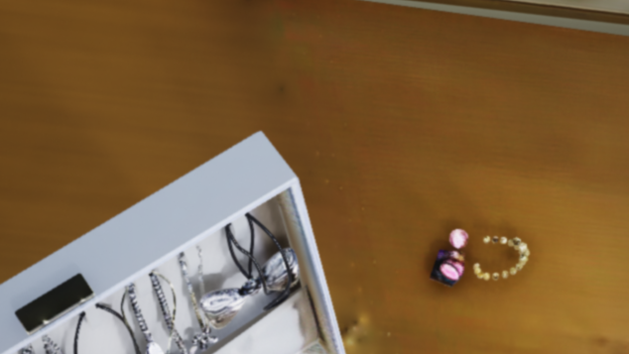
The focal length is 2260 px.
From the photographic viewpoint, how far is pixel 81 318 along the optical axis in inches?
38.79

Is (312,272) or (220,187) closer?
(220,187)

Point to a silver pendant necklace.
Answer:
(276, 278)

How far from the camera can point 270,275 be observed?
1021mm

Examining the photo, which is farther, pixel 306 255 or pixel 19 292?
pixel 306 255

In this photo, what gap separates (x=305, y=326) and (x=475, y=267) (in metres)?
0.131

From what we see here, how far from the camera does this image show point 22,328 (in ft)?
3.068

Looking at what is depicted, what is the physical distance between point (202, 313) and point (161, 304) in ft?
0.119

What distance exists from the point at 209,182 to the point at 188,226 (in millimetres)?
23

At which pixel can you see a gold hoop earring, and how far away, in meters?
[524,259], 1.167 meters

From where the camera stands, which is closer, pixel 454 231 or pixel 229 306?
pixel 229 306

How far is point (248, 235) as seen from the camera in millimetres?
1017

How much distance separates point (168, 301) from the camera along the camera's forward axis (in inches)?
40.08

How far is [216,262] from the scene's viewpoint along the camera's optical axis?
1.018 metres

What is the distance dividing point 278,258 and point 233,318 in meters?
0.053

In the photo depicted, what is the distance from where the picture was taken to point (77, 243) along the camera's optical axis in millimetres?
956

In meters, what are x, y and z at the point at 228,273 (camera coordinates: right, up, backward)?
(-0.039, -0.044, -1.029)

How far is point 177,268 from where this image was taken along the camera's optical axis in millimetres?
1004

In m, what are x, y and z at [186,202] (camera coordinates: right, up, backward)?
(-0.054, -0.011, -0.959)
